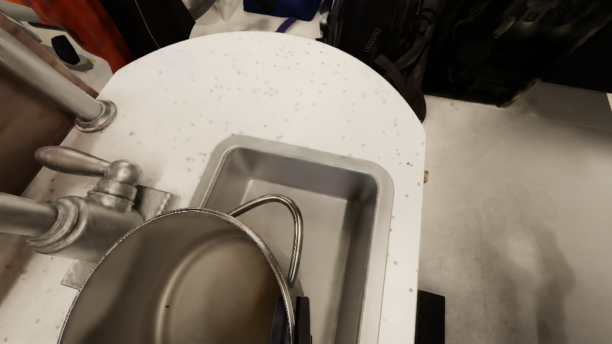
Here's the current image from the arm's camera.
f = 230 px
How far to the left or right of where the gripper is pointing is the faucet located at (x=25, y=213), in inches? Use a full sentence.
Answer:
Compared with the fingertips, the faucet located at (x=25, y=213) sits off to the side by 5.7 inches left.
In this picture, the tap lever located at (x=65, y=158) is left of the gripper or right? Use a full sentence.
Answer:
To line up with the tap lever located at (x=65, y=158), the gripper must shift left.
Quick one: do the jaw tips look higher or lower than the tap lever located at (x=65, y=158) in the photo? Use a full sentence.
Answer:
In the photo, the jaw tips appear lower than the tap lever located at (x=65, y=158).
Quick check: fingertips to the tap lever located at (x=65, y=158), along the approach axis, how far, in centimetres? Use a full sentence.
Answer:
The along-axis distance from the fingertips to the tap lever located at (x=65, y=158) works out to 7.4 centimetres.
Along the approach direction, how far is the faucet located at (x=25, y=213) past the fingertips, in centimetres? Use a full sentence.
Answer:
The fingertips would draw even with the faucet located at (x=25, y=213) after a forward move of 1.6 centimetres.
